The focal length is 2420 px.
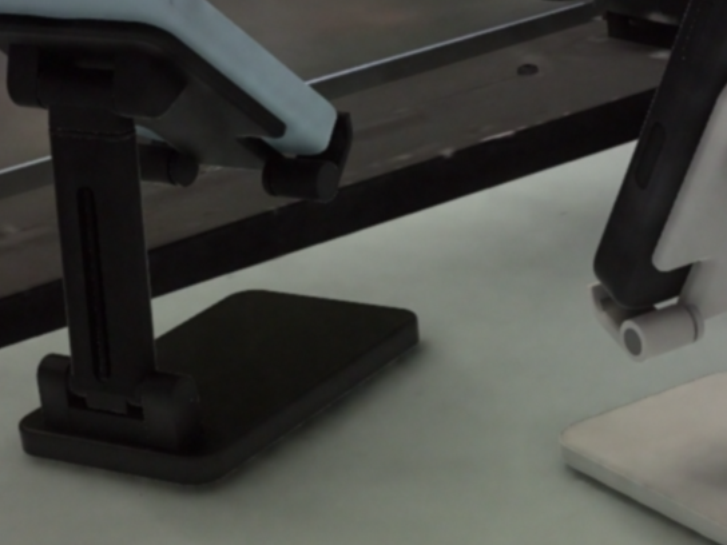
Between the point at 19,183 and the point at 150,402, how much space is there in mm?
292

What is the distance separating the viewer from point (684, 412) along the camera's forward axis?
2.122 ft

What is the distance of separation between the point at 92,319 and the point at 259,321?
0.293 ft

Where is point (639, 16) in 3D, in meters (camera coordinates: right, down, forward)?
(0.115, -0.106, 1.005)

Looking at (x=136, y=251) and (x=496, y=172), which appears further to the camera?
(x=496, y=172)

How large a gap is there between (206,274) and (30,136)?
18.2cm

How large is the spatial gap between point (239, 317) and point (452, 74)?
0.966ft

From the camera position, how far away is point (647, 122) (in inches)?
21.91

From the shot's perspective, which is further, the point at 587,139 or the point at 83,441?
the point at 587,139

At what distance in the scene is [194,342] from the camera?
73.0 cm

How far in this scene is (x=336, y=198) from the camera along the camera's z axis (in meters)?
0.882

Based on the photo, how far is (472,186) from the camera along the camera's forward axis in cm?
91.6

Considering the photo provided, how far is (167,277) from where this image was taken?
84.7 cm

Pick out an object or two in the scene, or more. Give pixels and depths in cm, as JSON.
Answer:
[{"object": "black phone stand", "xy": [231, 392], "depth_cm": 69.0}]

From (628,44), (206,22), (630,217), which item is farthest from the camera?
(628,44)

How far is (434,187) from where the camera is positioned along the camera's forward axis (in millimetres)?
906

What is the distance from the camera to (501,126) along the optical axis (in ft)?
3.062

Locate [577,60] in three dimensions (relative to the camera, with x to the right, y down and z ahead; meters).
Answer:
(0.090, -0.089, 1.010)
